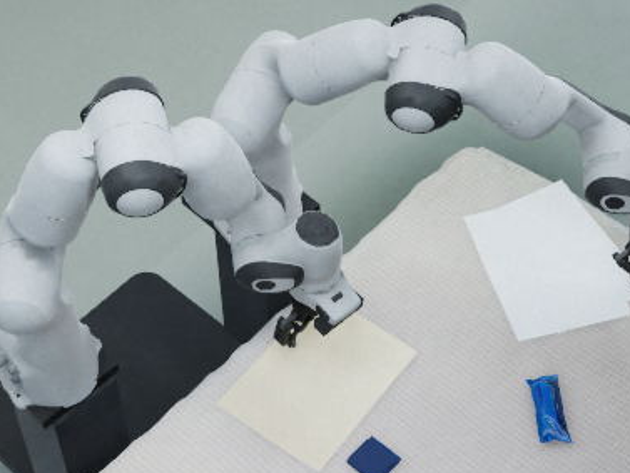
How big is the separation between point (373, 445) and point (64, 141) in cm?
78.1

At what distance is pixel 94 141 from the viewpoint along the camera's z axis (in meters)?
2.18

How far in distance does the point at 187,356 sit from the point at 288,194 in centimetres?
73.9

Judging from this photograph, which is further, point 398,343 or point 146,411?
point 146,411

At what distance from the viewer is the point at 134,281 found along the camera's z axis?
3.53 m

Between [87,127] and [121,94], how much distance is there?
0.228ft

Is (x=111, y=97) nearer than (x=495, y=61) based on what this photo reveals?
Yes

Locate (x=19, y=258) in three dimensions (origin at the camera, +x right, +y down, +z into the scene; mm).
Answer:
(-454, 33, 2344)

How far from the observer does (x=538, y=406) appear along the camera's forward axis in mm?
2623

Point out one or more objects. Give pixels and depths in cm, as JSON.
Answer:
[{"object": "blue snack packet", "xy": [552, 406], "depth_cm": 261.5}, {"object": "cream paper sheet", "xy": [343, 380], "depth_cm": 267.7}, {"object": "white paper sheets", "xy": [553, 259], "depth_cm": 283.1}, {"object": "dark blue block", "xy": [368, 453], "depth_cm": 258.0}]

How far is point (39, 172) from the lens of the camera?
86.06 inches

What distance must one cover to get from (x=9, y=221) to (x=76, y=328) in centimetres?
26.2

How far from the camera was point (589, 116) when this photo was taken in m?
2.58

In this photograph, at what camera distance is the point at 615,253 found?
2.72 meters

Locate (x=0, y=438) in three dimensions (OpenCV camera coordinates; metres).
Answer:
(-0.674, 0.435, 3.277)

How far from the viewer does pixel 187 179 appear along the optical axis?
2.21 m

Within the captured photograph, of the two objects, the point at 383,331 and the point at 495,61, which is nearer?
the point at 495,61

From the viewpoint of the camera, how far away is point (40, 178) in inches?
86.07
